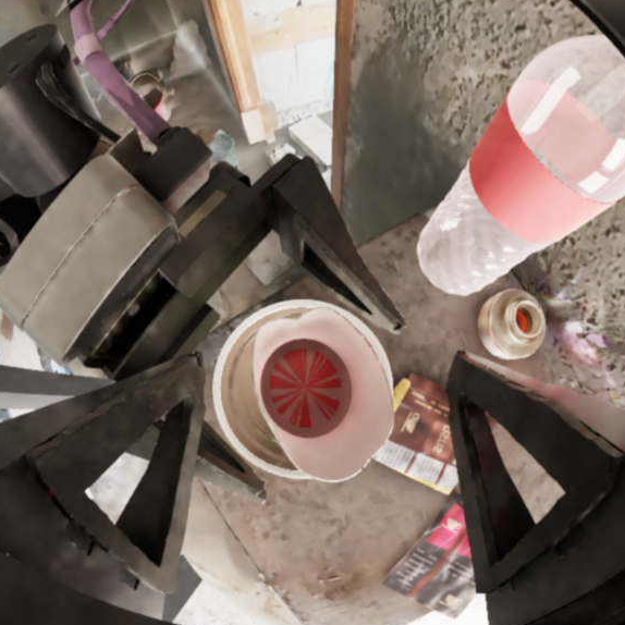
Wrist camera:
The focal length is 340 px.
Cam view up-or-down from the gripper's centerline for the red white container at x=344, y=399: down
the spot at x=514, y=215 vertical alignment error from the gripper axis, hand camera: 3.8 cm up
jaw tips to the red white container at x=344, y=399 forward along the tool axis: 5.2 cm
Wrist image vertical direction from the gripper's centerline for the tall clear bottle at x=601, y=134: up
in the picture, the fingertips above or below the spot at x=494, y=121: below
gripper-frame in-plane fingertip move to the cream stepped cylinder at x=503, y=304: 13.3 cm right / 4.3 cm down
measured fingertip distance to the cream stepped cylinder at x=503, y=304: 18.9 cm
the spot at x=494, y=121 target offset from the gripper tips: 7.0 cm right / 7.7 cm up / 6.1 cm forward
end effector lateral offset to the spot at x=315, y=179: 0.4 cm left
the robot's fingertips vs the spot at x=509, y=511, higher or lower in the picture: higher
